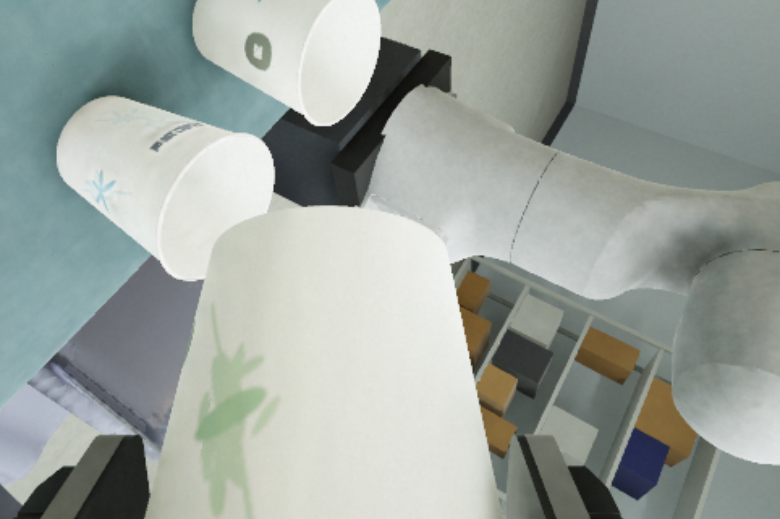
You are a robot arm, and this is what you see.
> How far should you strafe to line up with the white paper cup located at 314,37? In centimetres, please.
2.5 to the left
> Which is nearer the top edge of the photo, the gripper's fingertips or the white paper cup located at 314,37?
the white paper cup located at 314,37
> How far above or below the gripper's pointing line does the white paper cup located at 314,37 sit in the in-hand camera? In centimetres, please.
7.1 up
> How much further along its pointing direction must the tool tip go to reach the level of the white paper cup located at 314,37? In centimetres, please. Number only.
26.7
